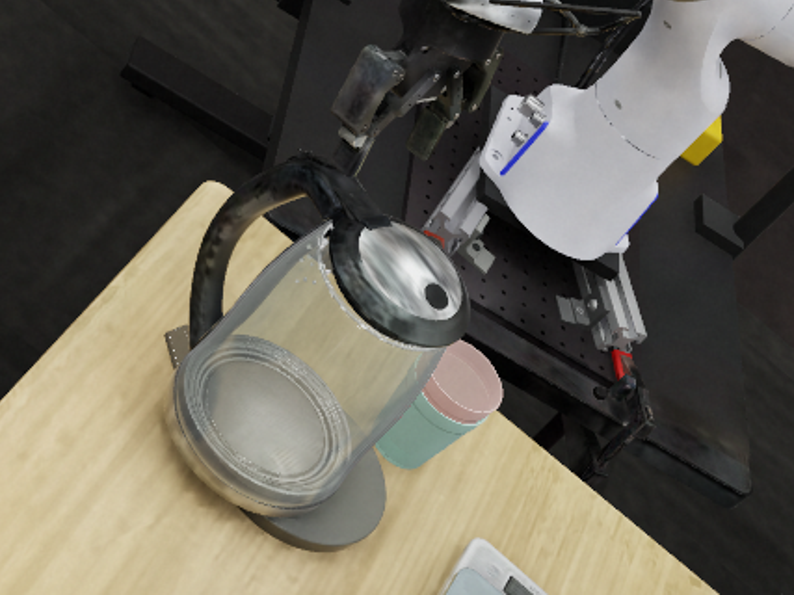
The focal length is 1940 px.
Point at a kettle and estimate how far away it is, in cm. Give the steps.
Pixel: (309, 387)
Endpoints: (188, 464), (388, 216)
Size in the image = √((388 - 188)² + (464 - 216)²) = 319 px
Physical size ≈ 24.2 cm
Depth = focal length · physical size / size in the image = 1940 · 24.2 / 319 = 147.2 cm
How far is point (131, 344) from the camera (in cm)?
153.6
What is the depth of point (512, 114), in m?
2.064
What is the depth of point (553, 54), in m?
2.363
